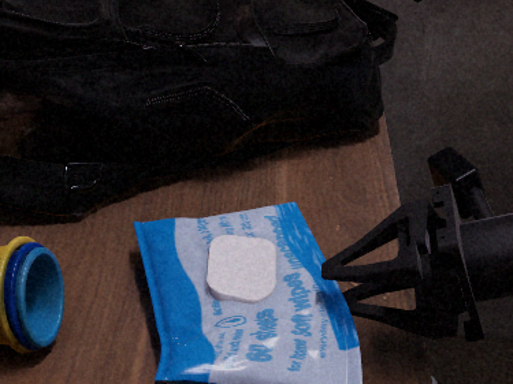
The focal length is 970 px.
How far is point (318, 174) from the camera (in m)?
0.976
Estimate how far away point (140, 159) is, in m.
0.928
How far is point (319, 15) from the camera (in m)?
0.988
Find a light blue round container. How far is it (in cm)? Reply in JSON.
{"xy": [40, 291], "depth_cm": 76.0}
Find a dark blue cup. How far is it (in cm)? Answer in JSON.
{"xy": [12, 321], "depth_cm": 69.3}
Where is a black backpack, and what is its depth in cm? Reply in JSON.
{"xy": [216, 75], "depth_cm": 90.2}
